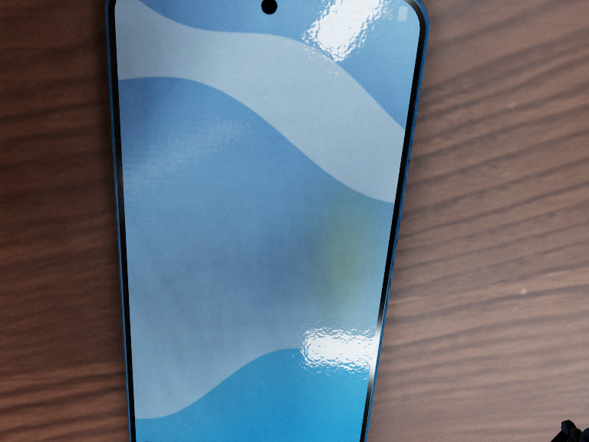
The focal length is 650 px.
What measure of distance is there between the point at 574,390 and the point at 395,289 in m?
0.07

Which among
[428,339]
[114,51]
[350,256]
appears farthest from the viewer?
[428,339]

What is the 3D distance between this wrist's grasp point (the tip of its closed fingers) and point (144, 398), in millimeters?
112

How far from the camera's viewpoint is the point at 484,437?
0.22 metres

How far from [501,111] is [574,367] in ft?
0.30

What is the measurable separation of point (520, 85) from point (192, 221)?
9.2 centimetres

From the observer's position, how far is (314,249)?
0.18 metres

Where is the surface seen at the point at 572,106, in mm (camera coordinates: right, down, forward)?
(72, -30, 170)

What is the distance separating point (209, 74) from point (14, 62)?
1.98 inches

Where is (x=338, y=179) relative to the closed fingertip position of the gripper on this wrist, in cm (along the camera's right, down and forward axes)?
(1.7, -4.5, 7.2)

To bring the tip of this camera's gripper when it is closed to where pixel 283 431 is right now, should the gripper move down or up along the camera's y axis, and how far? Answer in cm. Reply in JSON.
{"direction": "down", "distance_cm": 3.1}

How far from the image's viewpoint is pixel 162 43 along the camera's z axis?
0.15 metres

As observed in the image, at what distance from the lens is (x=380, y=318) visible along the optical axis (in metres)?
0.19

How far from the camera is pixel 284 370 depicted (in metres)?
0.20

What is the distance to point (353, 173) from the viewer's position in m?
0.17

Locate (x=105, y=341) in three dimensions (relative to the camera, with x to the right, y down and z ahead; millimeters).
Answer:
(-58, 37, 200)

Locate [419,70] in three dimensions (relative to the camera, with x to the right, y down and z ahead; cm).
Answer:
(3.0, -3.6, 15.7)

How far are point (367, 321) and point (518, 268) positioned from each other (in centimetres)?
4.7

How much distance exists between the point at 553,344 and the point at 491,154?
0.07 meters

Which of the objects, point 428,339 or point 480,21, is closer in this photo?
point 480,21

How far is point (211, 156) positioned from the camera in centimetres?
16.6

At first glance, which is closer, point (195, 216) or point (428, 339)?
point (195, 216)

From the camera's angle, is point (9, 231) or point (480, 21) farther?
point (9, 231)

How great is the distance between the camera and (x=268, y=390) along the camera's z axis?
199mm

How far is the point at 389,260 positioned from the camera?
17.9 cm

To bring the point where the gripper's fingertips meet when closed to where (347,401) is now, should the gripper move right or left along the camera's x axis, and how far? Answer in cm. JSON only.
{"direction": "right", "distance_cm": 2.2}

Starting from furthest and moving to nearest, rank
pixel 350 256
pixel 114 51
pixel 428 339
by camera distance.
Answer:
1. pixel 428 339
2. pixel 350 256
3. pixel 114 51
